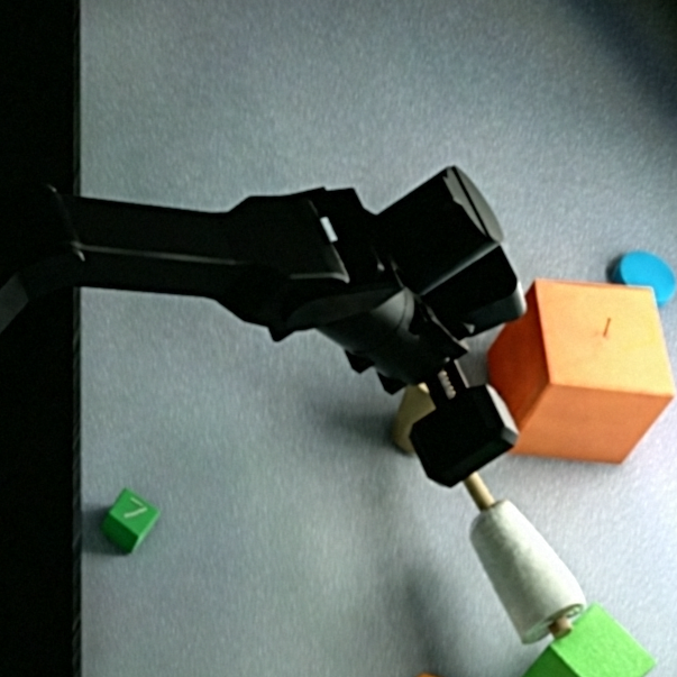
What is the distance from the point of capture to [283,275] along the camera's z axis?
1315 mm

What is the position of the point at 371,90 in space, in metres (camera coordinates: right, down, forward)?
(0.027, -0.209, 1.936)

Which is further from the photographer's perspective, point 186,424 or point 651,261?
point 651,261

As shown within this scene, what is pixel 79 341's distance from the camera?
1687 millimetres

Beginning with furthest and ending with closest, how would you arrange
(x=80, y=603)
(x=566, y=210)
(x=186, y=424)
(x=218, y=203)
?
(x=566, y=210)
(x=218, y=203)
(x=186, y=424)
(x=80, y=603)

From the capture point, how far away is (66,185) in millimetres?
2309

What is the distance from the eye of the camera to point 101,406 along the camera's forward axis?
1.656 metres

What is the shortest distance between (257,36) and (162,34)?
0.085m

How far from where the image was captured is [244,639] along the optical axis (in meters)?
1.583

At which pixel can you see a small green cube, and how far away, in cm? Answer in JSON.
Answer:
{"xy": [133, 515], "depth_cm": 158.1}

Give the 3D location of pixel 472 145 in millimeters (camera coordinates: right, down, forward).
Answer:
(113, -163, 1938)

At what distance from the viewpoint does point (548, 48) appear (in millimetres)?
2040

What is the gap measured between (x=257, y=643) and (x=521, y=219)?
49.1cm

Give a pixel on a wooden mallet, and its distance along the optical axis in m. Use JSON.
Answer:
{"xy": [547, 592], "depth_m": 1.584}

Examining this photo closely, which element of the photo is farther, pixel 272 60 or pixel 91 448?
pixel 272 60

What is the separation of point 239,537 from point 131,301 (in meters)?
0.209

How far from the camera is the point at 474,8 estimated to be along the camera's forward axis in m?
2.039

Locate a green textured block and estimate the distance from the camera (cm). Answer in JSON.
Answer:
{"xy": [604, 670], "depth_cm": 159.2}

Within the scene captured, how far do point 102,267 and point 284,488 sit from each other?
0.453 metres

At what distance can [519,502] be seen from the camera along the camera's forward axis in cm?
173.2

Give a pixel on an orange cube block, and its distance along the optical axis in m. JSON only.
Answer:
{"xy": [621, 383], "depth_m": 1.703}
